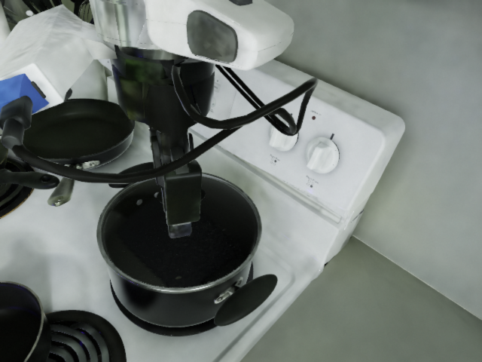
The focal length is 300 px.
> Is the stove knob at pixel (323, 148)'s width under 100 mm?
(1) No
(2) Yes
(2)
